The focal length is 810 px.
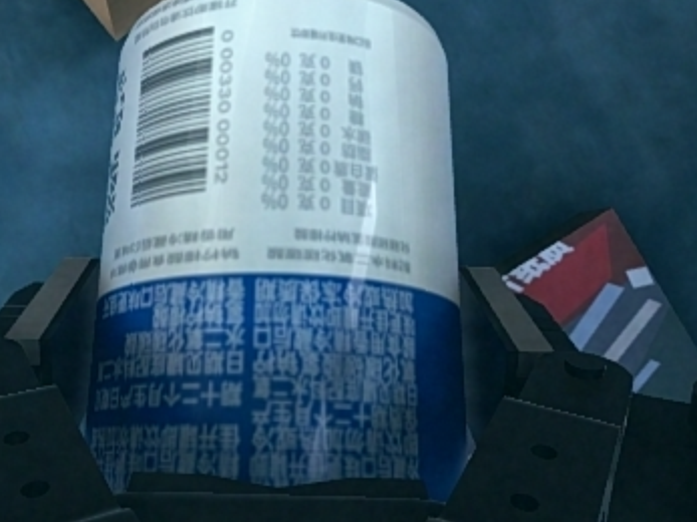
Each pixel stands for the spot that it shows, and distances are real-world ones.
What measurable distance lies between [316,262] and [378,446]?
2.7 cm

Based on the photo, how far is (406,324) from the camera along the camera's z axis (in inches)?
4.78

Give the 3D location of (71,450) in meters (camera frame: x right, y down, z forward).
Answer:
(-0.027, 0.018, 0.077)

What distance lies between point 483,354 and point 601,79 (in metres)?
0.15

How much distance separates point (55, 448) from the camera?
7.7 centimetres

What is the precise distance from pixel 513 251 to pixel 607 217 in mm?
28

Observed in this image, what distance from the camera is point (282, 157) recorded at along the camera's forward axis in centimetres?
12.0

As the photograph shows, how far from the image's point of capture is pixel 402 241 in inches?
4.90

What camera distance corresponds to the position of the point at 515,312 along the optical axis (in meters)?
0.13

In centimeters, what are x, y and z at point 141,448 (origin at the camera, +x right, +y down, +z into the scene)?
(-2.9, 2.6, 11.3)

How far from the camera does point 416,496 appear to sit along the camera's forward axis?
86 mm

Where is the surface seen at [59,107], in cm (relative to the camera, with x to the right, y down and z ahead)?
(-7.9, -4.2, 21.1)

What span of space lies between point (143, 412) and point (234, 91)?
50mm

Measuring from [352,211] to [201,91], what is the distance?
1.20 inches

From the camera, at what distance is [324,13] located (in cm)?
12.7

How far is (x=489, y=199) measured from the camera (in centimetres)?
23.8

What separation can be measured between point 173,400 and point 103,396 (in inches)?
0.63

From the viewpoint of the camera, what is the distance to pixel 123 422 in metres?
0.12
